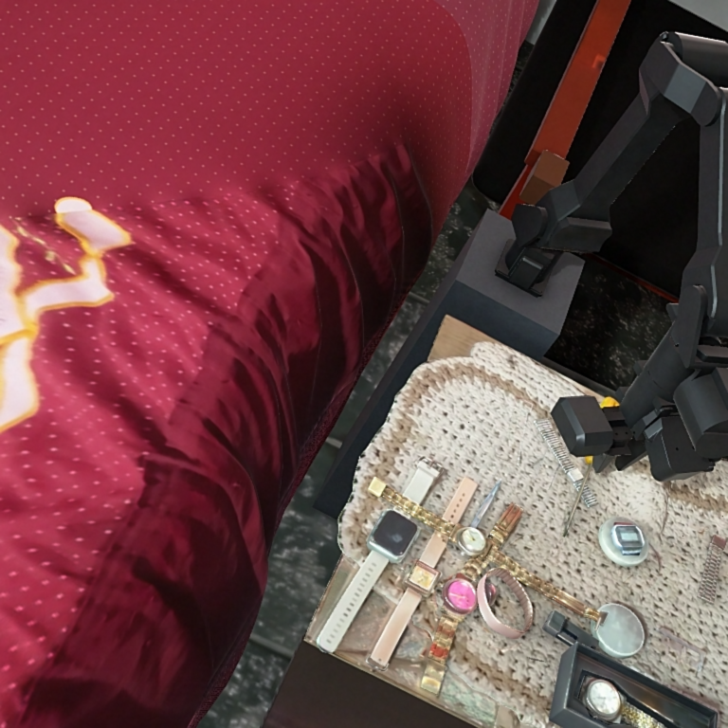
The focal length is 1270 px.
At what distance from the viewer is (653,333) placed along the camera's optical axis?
2377 millimetres

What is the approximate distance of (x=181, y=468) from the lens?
3.579ft

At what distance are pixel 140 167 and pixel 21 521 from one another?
1.382ft

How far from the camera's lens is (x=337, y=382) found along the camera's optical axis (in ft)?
4.728

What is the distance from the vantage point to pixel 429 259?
2.304 metres

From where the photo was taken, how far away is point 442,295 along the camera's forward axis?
5.194 ft

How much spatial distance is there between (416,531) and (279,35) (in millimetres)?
594

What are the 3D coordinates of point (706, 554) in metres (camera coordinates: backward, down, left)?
(-1.391, 0.208, -0.374)

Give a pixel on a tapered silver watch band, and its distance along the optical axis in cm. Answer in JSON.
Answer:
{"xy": [712, 565], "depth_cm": 137.9}

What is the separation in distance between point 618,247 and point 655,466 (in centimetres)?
73.0

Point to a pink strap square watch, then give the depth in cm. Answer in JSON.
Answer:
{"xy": [419, 583], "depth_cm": 123.5}

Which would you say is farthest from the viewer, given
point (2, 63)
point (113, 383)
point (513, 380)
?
point (513, 380)

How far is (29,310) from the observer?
1136 mm

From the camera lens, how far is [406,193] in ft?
4.819

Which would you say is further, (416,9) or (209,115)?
(416,9)

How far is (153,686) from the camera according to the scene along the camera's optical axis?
3.528 feet

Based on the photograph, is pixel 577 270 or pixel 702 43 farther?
pixel 577 270

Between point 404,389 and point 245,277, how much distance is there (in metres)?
0.240

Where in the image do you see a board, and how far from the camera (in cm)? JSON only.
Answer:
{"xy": [371, 611], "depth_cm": 121.2}

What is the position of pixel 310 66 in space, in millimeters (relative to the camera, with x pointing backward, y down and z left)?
(-1439, -336, 61)

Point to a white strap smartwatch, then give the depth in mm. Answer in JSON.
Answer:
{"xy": [382, 540], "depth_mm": 1242}

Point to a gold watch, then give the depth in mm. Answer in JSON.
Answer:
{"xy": [460, 534], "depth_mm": 1278}
